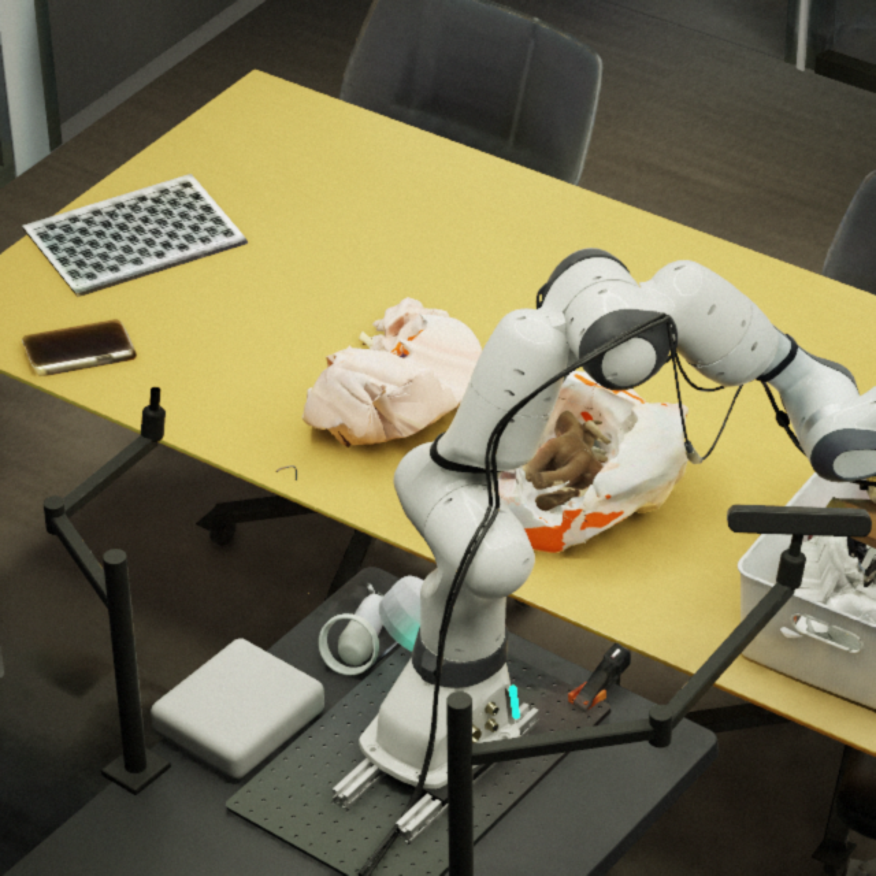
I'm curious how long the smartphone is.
roughly 16 centimeters
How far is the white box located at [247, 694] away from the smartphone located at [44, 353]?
roughly 86 centimeters
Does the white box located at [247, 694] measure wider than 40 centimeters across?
no
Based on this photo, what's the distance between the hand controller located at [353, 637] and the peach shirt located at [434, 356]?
roughly 59 centimeters
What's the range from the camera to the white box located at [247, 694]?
roughly 415 centimeters
